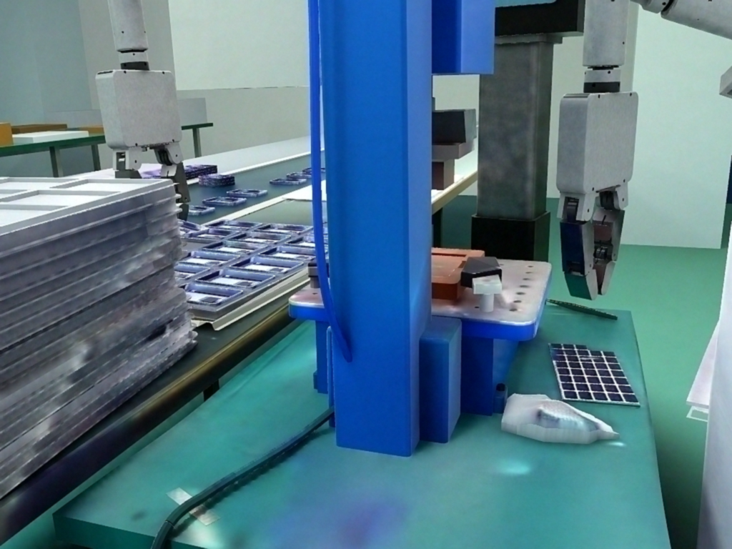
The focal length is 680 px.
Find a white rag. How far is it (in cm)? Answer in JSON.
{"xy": [550, 414], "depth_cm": 65.3}
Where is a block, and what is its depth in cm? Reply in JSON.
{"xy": [489, 278], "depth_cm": 70.4}
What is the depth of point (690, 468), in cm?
192.7
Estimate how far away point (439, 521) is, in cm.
53.7
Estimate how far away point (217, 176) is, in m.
2.153
